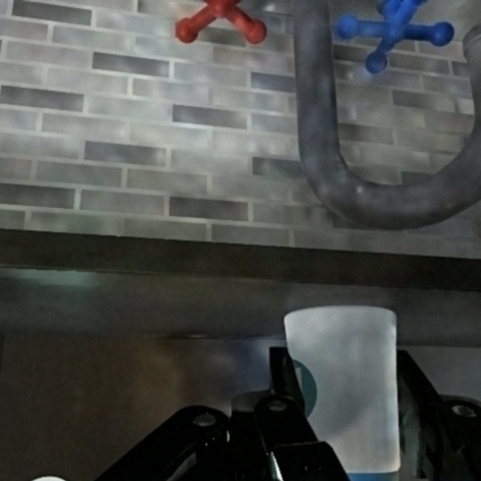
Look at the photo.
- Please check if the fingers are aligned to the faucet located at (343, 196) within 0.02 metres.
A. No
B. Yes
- A
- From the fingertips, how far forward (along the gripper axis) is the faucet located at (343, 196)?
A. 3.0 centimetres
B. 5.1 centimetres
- B
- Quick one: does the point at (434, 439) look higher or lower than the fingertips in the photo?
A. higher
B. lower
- B
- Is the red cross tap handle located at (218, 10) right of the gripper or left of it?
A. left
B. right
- A
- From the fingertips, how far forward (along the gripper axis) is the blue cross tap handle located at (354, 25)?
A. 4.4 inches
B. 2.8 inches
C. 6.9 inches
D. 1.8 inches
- A
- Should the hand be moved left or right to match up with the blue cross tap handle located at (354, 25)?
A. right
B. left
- A
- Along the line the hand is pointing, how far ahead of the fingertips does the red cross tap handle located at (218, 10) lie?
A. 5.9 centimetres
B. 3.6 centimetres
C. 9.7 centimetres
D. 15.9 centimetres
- C
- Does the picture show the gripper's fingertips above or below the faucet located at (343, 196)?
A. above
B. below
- B
